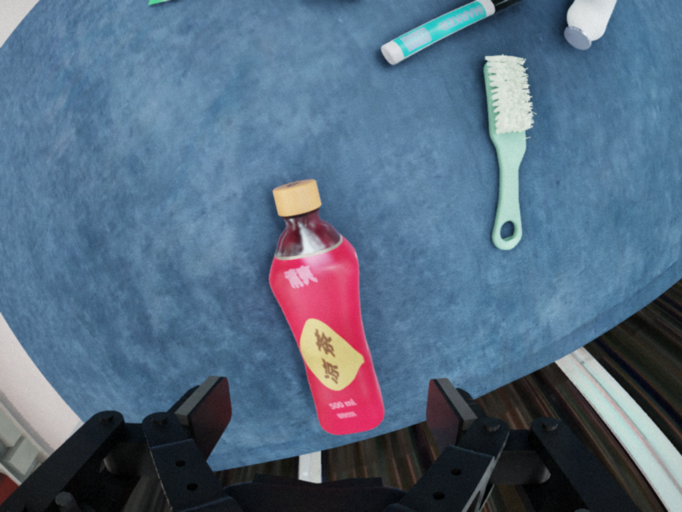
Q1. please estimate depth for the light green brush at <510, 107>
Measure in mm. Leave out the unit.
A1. 196

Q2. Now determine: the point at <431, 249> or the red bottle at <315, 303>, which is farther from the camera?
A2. point at <431, 249>

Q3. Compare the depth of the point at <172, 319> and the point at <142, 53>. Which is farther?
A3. point at <172, 319>

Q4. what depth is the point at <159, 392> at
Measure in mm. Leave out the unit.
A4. 314

